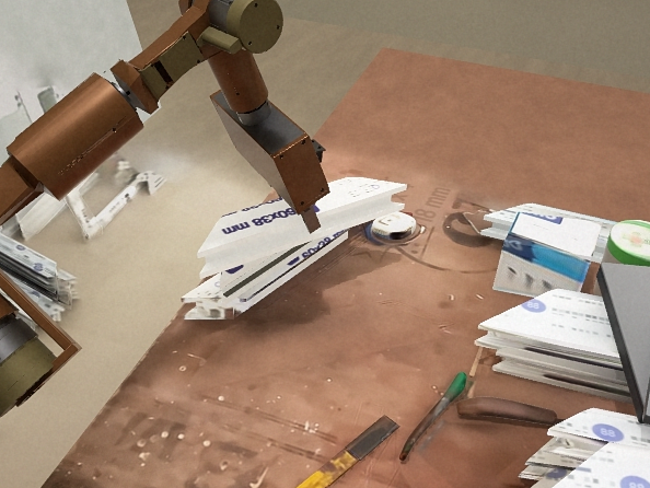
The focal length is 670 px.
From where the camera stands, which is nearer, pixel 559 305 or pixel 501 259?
pixel 559 305

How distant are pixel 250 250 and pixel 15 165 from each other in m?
0.315

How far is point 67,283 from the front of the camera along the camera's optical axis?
2.043 m

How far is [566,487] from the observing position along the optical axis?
1.986ft

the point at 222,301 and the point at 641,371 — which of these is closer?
the point at 641,371

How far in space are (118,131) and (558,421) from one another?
1.796 feet

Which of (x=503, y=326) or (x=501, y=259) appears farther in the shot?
(x=501, y=259)

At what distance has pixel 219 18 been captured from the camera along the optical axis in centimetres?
56.4

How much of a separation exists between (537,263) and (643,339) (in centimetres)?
18.4

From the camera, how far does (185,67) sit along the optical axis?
580 mm

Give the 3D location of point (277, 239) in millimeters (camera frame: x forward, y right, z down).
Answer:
(810, -57, -6)

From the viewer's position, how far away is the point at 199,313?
853 mm

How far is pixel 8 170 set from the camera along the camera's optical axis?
0.526m

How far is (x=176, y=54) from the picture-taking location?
0.569 meters

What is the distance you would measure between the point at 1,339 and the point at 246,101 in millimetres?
318

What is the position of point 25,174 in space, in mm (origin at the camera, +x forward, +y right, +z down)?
(528, -234, -54)

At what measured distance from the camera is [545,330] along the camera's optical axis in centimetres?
75.7
